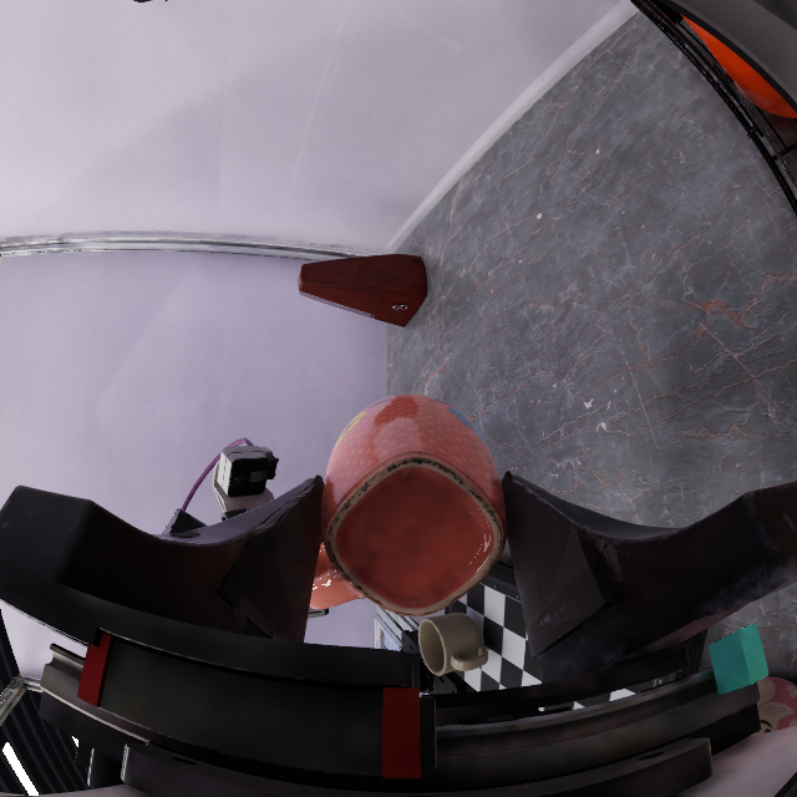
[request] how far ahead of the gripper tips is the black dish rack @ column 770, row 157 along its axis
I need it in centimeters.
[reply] 9.8 cm or so.
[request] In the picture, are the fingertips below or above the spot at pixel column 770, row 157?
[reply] The fingertips appear below the spot at pixel column 770, row 157 in the picture.
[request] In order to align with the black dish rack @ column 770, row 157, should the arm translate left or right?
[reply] Going by the photo, right.
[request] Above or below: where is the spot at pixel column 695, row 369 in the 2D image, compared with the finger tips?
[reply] In the 2D image, the spot at pixel column 695, row 369 is above the finger tips.
